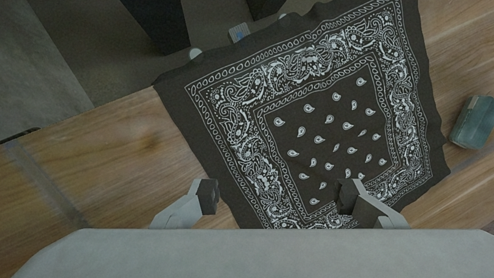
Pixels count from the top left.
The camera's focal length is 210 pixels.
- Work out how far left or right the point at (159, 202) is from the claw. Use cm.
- Left 20.7 centimetres
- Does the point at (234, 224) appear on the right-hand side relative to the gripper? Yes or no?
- No
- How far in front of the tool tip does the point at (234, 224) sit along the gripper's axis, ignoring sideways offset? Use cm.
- 18.2 centimetres
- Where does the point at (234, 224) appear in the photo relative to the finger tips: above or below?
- Below
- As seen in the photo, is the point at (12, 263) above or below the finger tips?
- Below
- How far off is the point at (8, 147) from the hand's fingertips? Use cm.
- 42.8 centimetres
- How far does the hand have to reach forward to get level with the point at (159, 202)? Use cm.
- 17.0 centimetres
